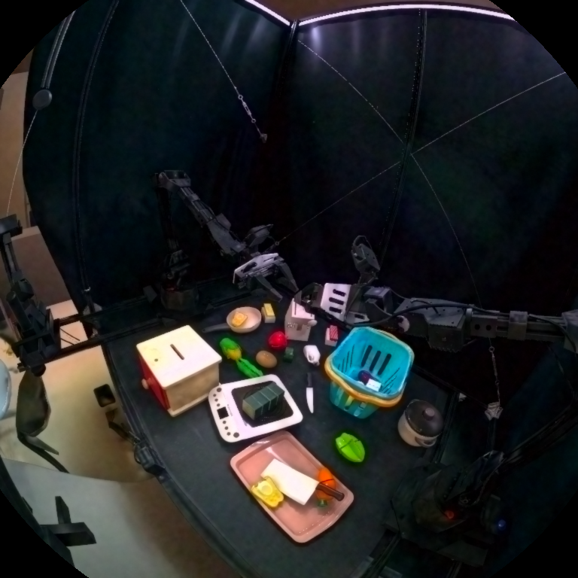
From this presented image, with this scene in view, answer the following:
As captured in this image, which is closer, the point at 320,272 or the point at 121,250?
the point at 121,250

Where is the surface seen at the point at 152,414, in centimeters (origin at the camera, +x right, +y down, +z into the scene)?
(-30.6, 28.0, 43.2)

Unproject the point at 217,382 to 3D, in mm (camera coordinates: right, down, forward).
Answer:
(-171, 223, 530)

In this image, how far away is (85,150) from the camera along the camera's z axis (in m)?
0.447

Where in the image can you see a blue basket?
[402, 351]

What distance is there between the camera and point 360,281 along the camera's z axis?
1.336ft

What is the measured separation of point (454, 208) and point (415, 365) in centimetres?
51.2

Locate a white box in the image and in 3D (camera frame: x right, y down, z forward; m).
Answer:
[171, 354], at (-0.258, 0.143, 0.475)

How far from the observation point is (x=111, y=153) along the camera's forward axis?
50.7 cm

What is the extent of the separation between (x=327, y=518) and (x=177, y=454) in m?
0.311

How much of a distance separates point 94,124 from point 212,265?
73.7 centimetres

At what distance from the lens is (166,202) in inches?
26.21

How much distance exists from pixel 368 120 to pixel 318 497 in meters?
0.994

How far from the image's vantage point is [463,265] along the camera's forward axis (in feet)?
1.837

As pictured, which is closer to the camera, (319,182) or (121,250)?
(121,250)

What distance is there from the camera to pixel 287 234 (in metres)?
0.976

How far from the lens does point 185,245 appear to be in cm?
89.4

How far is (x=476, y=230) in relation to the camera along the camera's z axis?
1.679 feet

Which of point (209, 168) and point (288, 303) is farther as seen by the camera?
point (288, 303)
